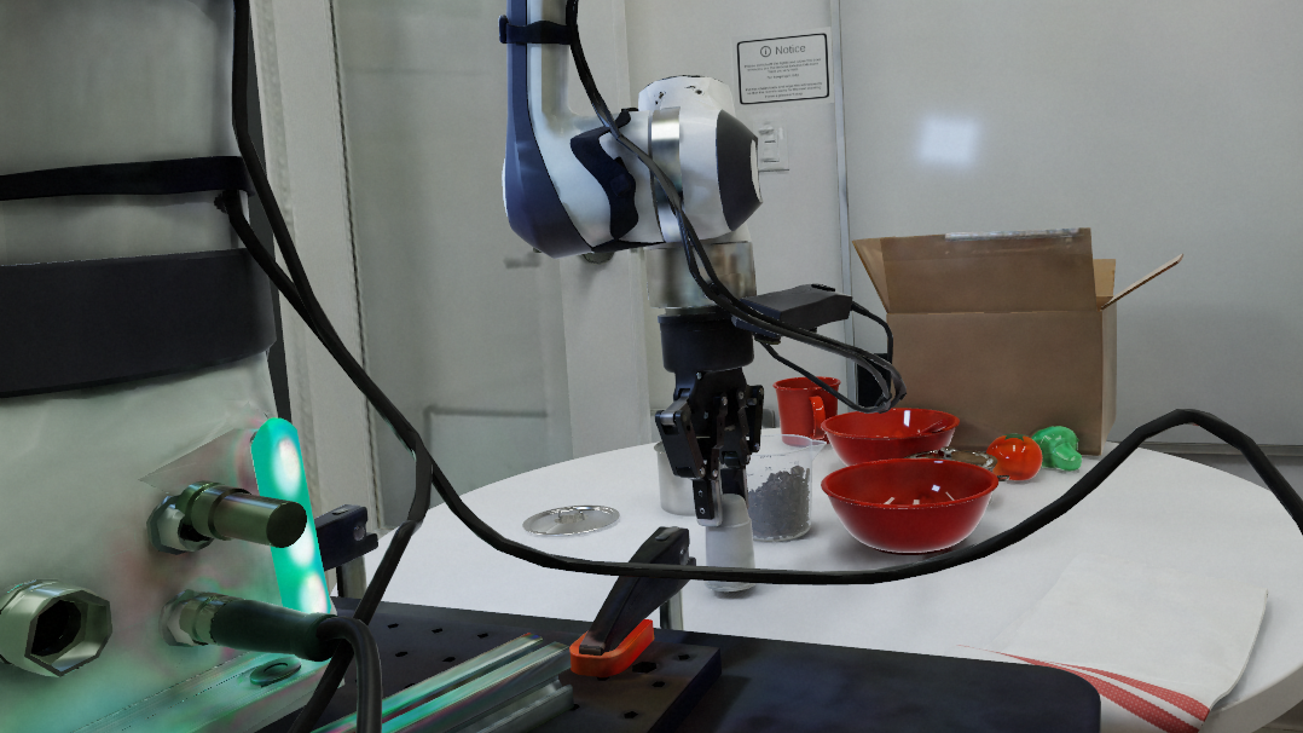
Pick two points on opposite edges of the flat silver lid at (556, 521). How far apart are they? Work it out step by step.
Real span ≈ 9.9 cm
Edge pixels: (522, 525), (619, 514)
Span in the image = √((619 − 522)² + (525 − 514)²) = 98 px
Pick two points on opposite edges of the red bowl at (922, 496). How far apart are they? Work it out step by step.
Real span ≈ 13.4 cm
Edge pixels: (833, 506), (986, 506)
Span in the image = 986 − 833 = 153 px
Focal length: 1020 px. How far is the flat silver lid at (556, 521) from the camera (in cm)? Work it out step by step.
Depth = focal length × real span ÷ span in the image = 1020 × 9.9 ÷ 98 = 103.0 cm
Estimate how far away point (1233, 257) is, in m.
1.893
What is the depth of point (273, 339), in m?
0.362
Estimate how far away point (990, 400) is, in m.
1.239
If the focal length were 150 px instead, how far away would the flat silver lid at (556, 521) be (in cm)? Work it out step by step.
Depth = focal length × real span ÷ span in the image = 150 × 9.9 ÷ 98 = 15.2 cm
